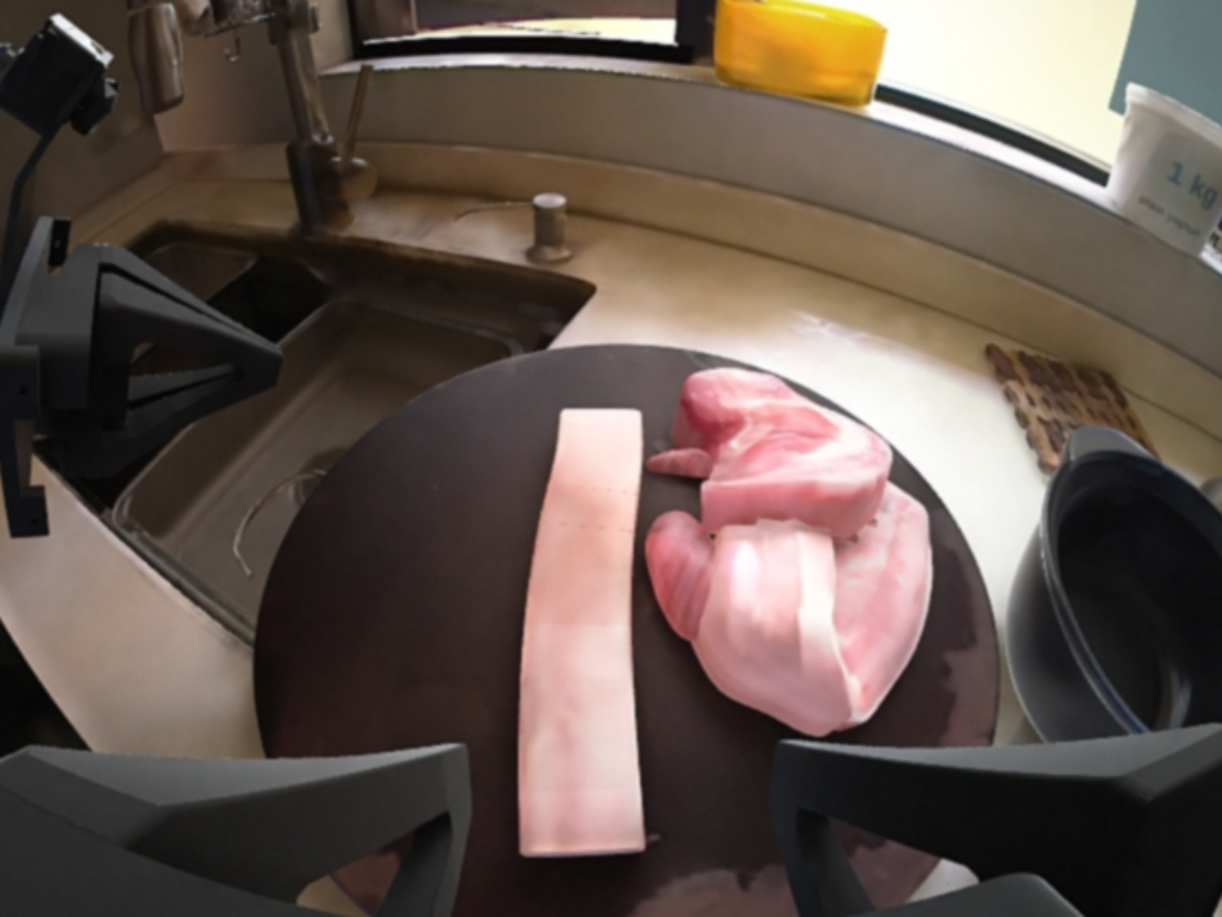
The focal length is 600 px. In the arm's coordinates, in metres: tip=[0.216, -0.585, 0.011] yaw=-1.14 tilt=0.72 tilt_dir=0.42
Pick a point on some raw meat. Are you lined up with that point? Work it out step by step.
Raw meat: at (778, 660)
Spot straight below the gripper: (610, 835)
Offset right in the image ~ 0.056 m
Offset up in the image ~ 0.055 m
Image right, in the arm's axes = (cos(yaw), sin(yaw)) = (cos(-1.14), sin(-1.14)) = (0.418, -0.909)
Image up, in the arm's axes = (-sin(yaw), cos(yaw)) = (0.909, 0.418)
Move = offset right * image right + offset up * image up = 0.056 * (0.418, -0.909) + 0.055 * (0.909, 0.418) = (0.073, -0.028) m
Goal = tip + move = (0.216, -0.585) + (0.073, -0.028) = (0.289, -0.613) m
Length of the move = sqrt(0.073**2 + (-0.028)**2) = 0.078 m
Lined up (within 0.02 m)? 0.078 >= 0.02, so no
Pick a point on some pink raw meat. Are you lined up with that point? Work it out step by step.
Pink raw meat: at (764, 423)
Spot straight below the gripper: (610, 835)
Offset right in the image ~ 0.071 m
Offset up in the image ~ 0.170 m
Image right, in the arm's axes = (cos(yaw), sin(yaw)) = (cos(-1.14), sin(-1.14)) = (0.418, -0.909)
Image up, in the arm's axes = (-sin(yaw), cos(yaw)) = (0.909, 0.418)
Move = offset right * image right + offset up * image up = 0.071 * (0.418, -0.909) + 0.170 * (0.909, 0.418) = (0.184, 0.007) m
Goal = tip + move = (0.216, -0.585) + (0.184, 0.007) = (0.400, -0.578) m
Length of the move = sqrt(0.184**2 + 0.007**2) = 0.184 m
Lined up (within 0.02 m)? 0.184 >= 0.02, so no
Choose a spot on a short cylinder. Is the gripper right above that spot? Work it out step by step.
Short cylinder: at (550, 212)
Spot straight below the gripper: (610, 835)
Offset right in the image ~ -0.043 m
Offset up in the image ~ 0.436 m
Image right, in the arm's axes = (cos(yaw), sin(yaw)) = (cos(-1.14), sin(-1.14)) = (0.418, -0.909)
Image up, in the arm's axes = (-sin(yaw), cos(yaw)) = (0.909, 0.418)
Move = offset right * image right + offset up * image up = -0.043 * (0.418, -0.909) + 0.436 * (0.909, 0.418) = (0.378, 0.221) m
Goal = tip + move = (0.216, -0.585) + (0.378, 0.221) = (0.594, -0.364) m
Length of the move = sqrt(0.378**2 + 0.221**2) = 0.438 m
Lined up (within 0.02 m)? 0.438 >= 0.02, so no
